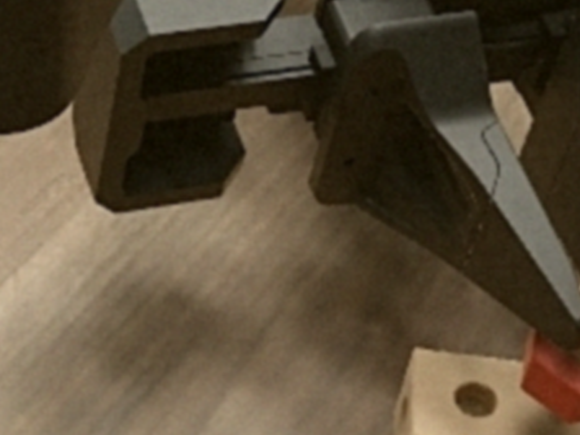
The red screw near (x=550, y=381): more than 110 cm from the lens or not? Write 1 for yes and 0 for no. 0
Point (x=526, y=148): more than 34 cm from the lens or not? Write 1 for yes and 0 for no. 1
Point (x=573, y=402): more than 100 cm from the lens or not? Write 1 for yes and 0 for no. 0
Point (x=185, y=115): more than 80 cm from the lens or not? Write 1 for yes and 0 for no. 0
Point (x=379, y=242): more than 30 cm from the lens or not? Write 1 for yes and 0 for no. 1
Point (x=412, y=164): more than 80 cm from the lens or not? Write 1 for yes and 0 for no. 0
